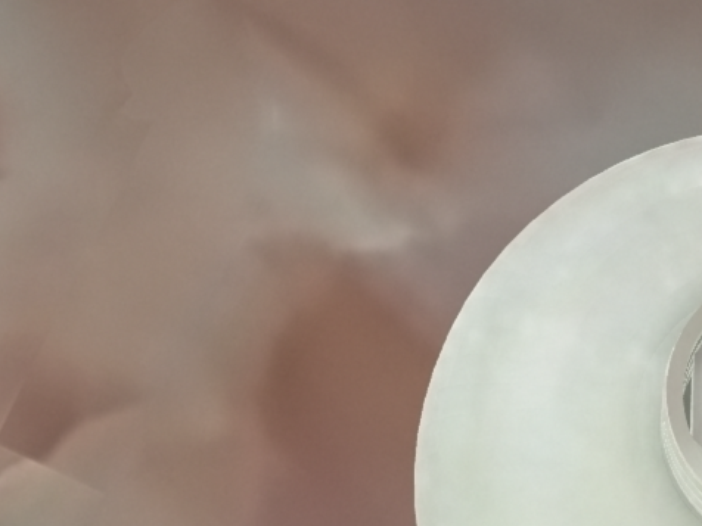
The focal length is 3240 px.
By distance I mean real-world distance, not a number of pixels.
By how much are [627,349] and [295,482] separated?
19.2 cm

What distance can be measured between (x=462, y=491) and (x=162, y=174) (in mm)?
200

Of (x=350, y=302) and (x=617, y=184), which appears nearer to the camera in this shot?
(x=617, y=184)

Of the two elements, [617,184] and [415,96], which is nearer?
[617,184]

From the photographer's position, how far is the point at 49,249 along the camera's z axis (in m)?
0.60

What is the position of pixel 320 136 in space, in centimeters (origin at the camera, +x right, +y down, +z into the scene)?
(-0.6, -2.4, 60.3)

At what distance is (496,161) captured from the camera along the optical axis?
59.9 cm

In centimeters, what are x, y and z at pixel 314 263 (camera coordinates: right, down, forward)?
(-0.7, 0.0, 59.7)

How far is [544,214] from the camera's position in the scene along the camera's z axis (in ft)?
1.42

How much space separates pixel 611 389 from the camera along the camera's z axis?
1.319ft

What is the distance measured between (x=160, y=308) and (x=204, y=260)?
0.01m

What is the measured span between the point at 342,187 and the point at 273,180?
0.043ft

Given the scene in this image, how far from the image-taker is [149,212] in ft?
1.98

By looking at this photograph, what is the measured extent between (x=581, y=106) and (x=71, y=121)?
95 mm

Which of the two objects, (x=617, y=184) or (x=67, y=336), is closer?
(x=617, y=184)

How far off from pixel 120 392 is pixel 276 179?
0.162 ft

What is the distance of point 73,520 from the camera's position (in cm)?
58.9

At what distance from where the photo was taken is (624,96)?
60.0 centimetres

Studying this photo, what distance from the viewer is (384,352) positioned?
0.59 metres

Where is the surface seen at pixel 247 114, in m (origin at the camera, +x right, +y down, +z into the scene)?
(-0.019, -0.028, 0.605)

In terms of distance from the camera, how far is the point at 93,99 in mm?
608
